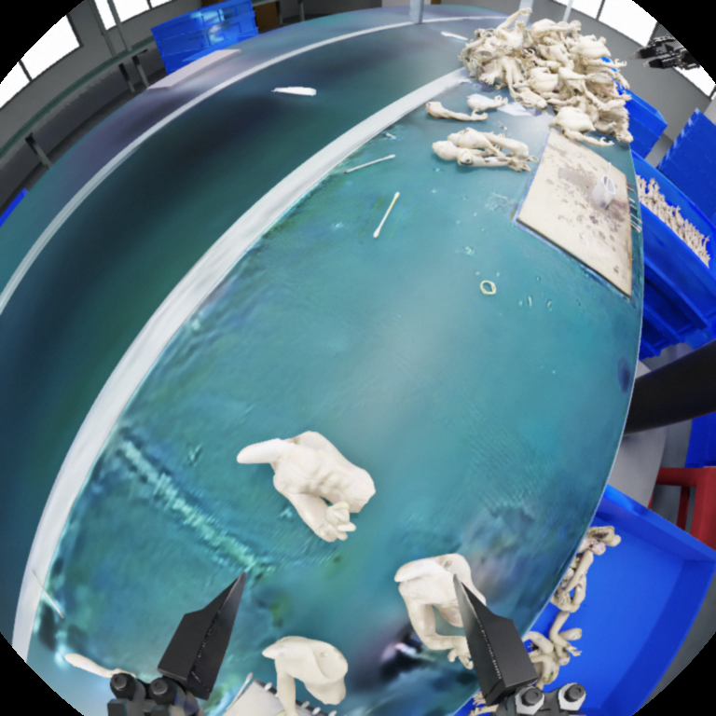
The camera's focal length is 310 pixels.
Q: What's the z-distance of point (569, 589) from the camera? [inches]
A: 9.8 in or so.
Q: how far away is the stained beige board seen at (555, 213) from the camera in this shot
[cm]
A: The camera is 28.1 cm from the stained beige board seen at (555, 213).
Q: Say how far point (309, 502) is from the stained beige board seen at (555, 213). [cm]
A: About 37.7 cm.
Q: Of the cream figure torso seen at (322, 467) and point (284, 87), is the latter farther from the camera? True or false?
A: True
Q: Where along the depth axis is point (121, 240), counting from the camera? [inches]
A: Maybe 11.7 in.
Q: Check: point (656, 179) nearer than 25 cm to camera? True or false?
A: False
